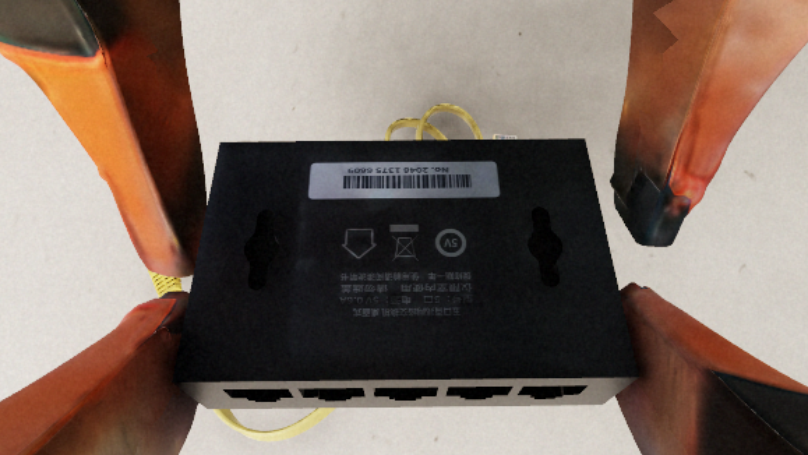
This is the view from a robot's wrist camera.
(1) left/right distance from the fingertips to the yellow ethernet cable seen at 288,430
Solution: 3.9 centimeters to the left
(2) how far is the yellow ethernet cable seen at 288,430 in front of gripper along the direction its pointing
Solution: 5.4 centimeters
(3) Report the yellow ethernet cable seen at 288,430's offset above or below the gripper's aim line in the gripper's frame.
Solution: 8.1 centimeters down
